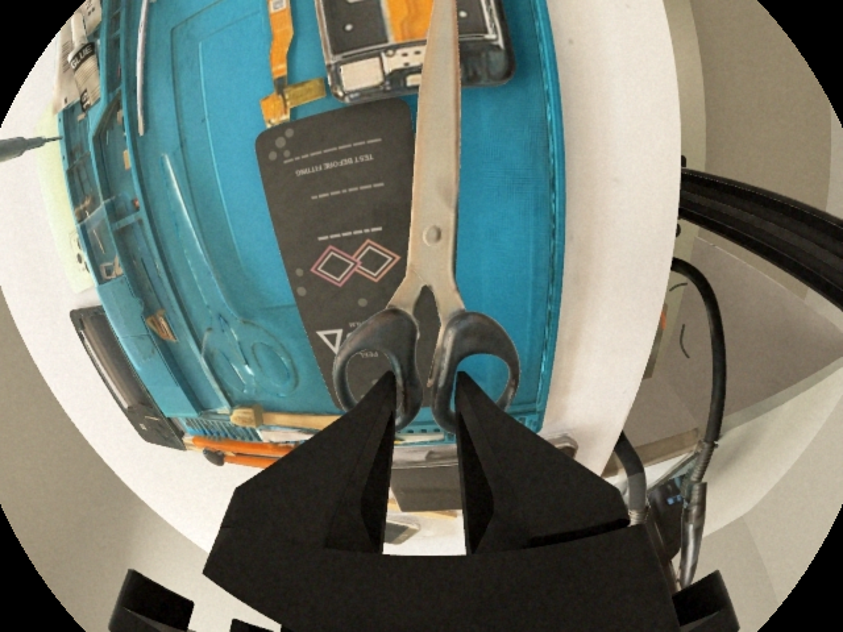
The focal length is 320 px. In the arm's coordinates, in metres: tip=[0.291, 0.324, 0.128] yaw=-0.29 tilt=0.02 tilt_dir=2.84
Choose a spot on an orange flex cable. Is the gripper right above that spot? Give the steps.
Orange flex cable: pixel (281, 103)
Going straight down, the gripper lands at: (427, 321)
Error right in the picture ≈ -0.065 m
Error up in the picture ≈ 0.105 m
Picture right, in the arm's axes = (cos(yaw), sin(yaw)) = (cos(-0.29), sin(-0.29)) = (0.958, -0.286)
Picture up, in the arm's axes = (-sin(yaw), cos(yaw)) = (0.286, 0.958)
Move = error right × picture right + error up × picture up = -0.065 × (0.958, -0.286) + 0.105 × (0.286, 0.958) = (-0.032, 0.119) m
New position = tip + move = (0.291, 0.324) + (-0.032, 0.119) = (0.259, 0.443) m
Length of the move = √((-0.032)² + 0.119²) = 0.123 m
Lined up (within 0.02 m)? 0.123 ≥ 0.02, so no
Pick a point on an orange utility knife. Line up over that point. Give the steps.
Orange utility knife: pixel (215, 452)
Going straight down, the gripper lands at: (427, 321)
Error right in the picture ≈ -0.176 m
Error up in the picture ≈ -0.129 m
Picture right, in the arm's axes = (cos(yaw), sin(yaw)) = (cos(-0.29), sin(-0.29)) = (0.958, -0.286)
Picture up, in the arm's axes = (-sin(yaw), cos(yaw)) = (0.286, 0.958)
Move = error right × picture right + error up × picture up = -0.176 × (0.958, -0.286) + (-0.129) × (0.286, 0.958) = (-0.206, -0.073) m
New position = tip + move = (0.291, 0.324) + (-0.206, -0.073) = (0.085, 0.251) m
Length of the move = √((-0.206)² + (-0.073)²) = 0.219 m
Lined up before the move (within 0.02 m)? 0.219 ≥ 0.02, so no
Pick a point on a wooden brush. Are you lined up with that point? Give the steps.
Wooden brush: pixel (243, 416)
Going straight down, the gripper lands at: (427, 321)
Error right in the picture ≈ -0.125 m
Error up in the picture ≈ -0.075 m
Picture right, in the arm's axes = (cos(yaw), sin(yaw)) = (cos(-0.29), sin(-0.29)) = (0.958, -0.286)
Picture up, in the arm's axes = (-sin(yaw), cos(yaw)) = (0.286, 0.958)
Move = error right × picture right + error up × picture up = -0.125 × (0.958, -0.286) + (-0.075) × (0.286, 0.958) = (-0.141, -0.036) m
New position = tip + move = (0.291, 0.324) + (-0.141, -0.036) = (0.150, 0.288) m
Length of the move = √((-0.141)² + (-0.036)²) = 0.146 m
Lined up (within 0.02 m)? 0.146 ≥ 0.02, so no
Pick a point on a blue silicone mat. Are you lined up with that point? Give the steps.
Blue silicone mat: pixel (203, 348)
Going straight down, the gripper lands at: (427, 321)
Error right in the picture ≈ -0.146 m
Error up in the picture ≈ -0.027 m
Picture right, in the arm's axes = (cos(yaw), sin(yaw)) = (cos(-0.29), sin(-0.29)) = (0.958, -0.286)
Picture up, in the arm's axes = (-sin(yaw), cos(yaw)) = (0.286, 0.958)
Move = error right × picture right + error up × picture up = -0.146 × (0.958, -0.286) + (-0.027) × (0.286, 0.958) = (-0.148, 0.016) m
New position = tip + move = (0.291, 0.324) + (-0.148, 0.016) = (0.143, 0.340) m
Length of the move = √((-0.148)² + 0.016²) = 0.149 m
Lined up (within 0.02 m)? 0.149 ≥ 0.02, so no
